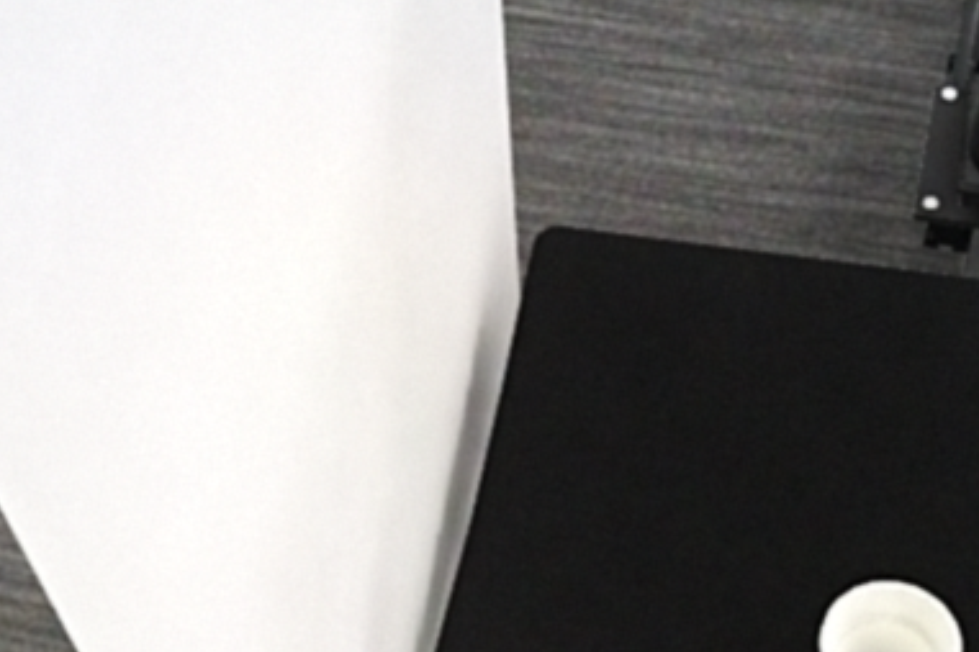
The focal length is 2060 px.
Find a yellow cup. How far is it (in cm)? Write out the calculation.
Location: (882, 622)
Endpoints: (822, 645), (960, 645)
Size in the image = 960 − 822 = 138 px
Physical size ≈ 7.3 cm
Depth = focal length × physical size ÷ size in the image = 2060 × 7.3 ÷ 138 = 109.0 cm
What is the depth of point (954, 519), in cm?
123.6
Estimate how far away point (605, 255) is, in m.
1.352
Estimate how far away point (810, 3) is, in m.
2.395
